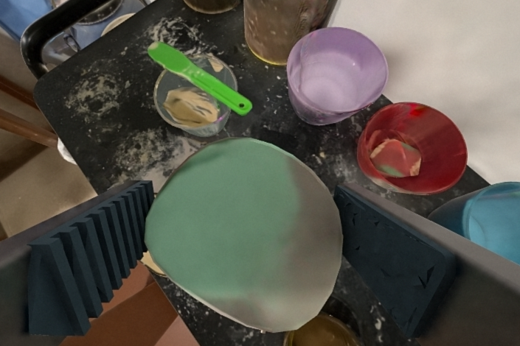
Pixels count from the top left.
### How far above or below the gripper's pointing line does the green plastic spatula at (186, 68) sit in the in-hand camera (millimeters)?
Around 96 mm up, I think.

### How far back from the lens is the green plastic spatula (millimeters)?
216 mm, roughly.

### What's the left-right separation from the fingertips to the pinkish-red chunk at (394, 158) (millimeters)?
Close to 177 mm to the right.

